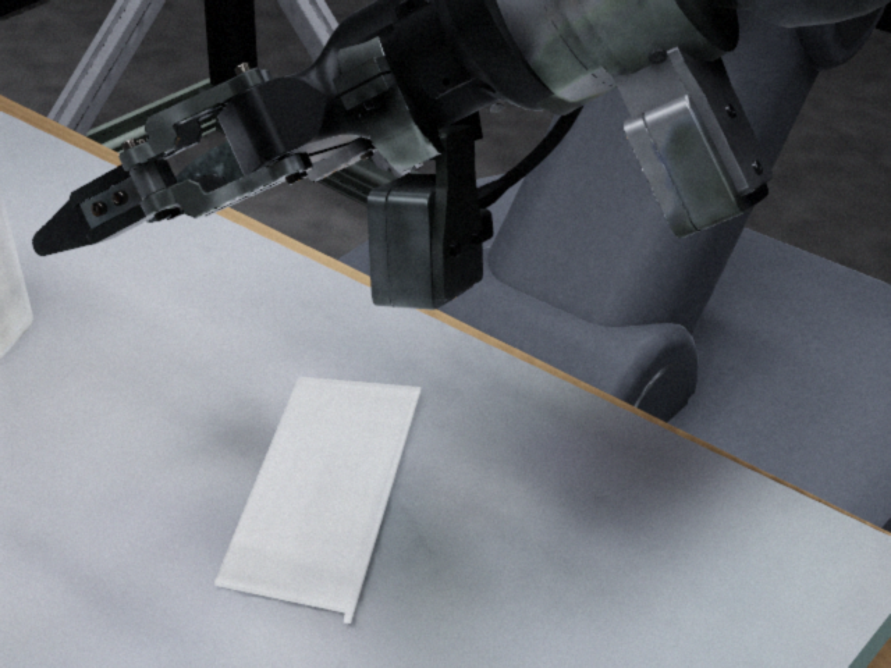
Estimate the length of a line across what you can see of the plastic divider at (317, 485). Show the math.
Actual size: about 5.4 cm
Edges: (260, 469), (385, 506)
Apparent size = sqrt((385 - 260)^2 + (506 - 469)^2) = 130 px
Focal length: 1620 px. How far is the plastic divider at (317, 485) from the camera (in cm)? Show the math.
Depth = focal length * actual size / apparent size = 1620 * 5.4 / 130 = 67.3 cm
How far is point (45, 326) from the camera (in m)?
0.731
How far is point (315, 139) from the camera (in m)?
0.539
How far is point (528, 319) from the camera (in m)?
1.249
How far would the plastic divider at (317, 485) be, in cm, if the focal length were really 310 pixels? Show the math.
Depth = focal length * actual size / apparent size = 310 * 5.4 / 130 = 12.9 cm
